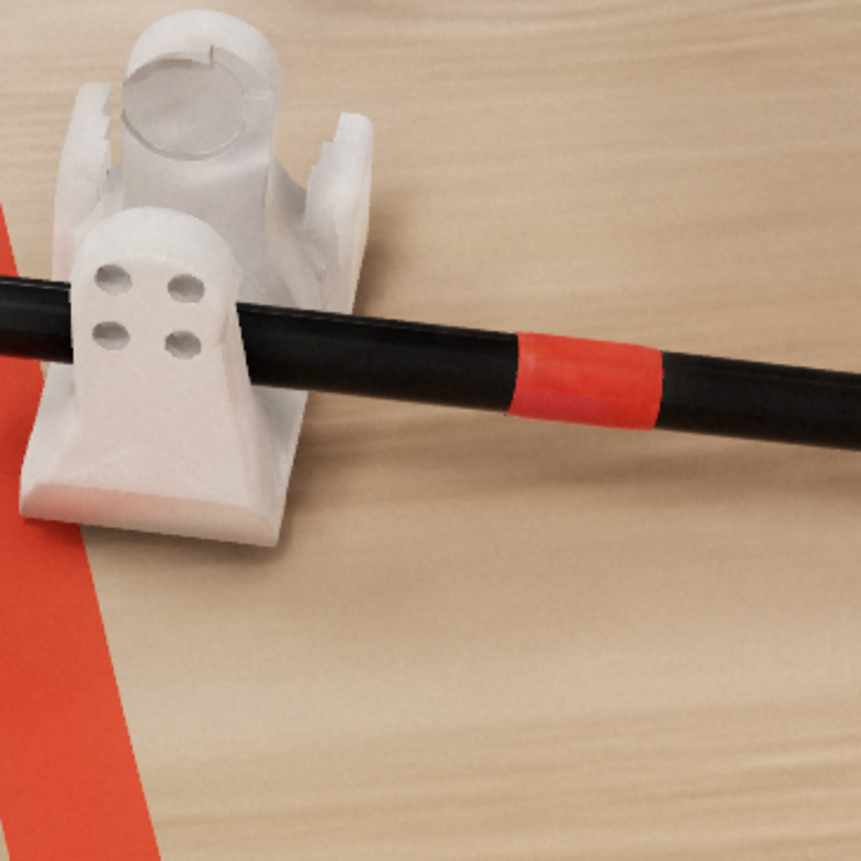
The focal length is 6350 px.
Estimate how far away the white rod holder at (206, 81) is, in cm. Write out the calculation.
Real size ≈ 7.3 cm
Edge pixels: (172, 534), (235, 17)
Size in pixels = sqrt((235 - 172)^2 + (534 - 17)^2) = 521 px
Depth = focal length * real size / size in pixels = 6350 * 7.3 / 521 = 89.0 cm
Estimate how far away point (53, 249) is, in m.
0.933
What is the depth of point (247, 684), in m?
0.880
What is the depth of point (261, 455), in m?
0.886
